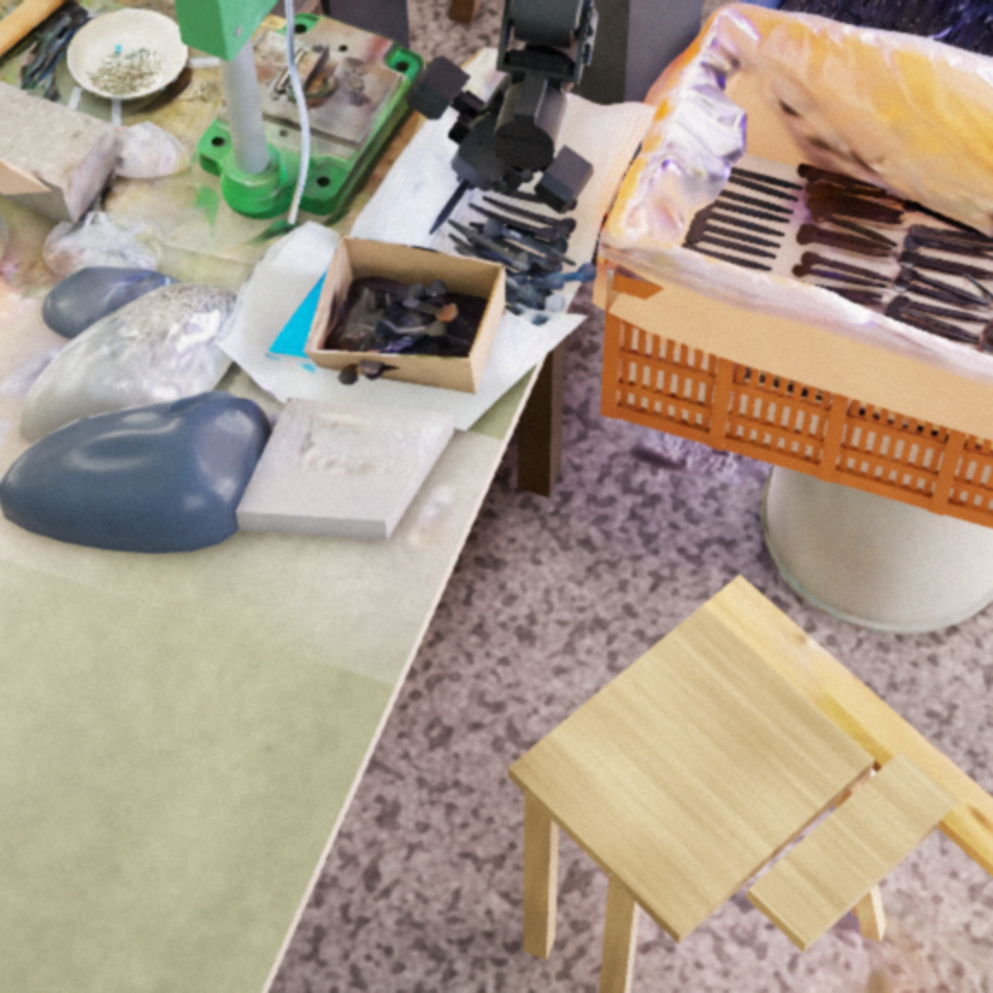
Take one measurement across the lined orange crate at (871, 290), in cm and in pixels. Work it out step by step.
Real span ≈ 45.2 cm
Edges: (817, 477), (944, 44)
Apparent span = √((944 − 817)² + (477 − 44)²) = 451 px
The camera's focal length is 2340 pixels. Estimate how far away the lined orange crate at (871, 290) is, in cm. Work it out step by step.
Distance from the camera = focal length × real span / apparent span = 2340 × 45.2 / 451 = 234.5 cm
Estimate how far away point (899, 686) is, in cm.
260.9
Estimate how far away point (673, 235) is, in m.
2.280
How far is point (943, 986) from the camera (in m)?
2.420
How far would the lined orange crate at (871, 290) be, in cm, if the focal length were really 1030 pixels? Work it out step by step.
Distance from the camera = focal length × real span / apparent span = 1030 × 45.2 / 451 = 103.2 cm
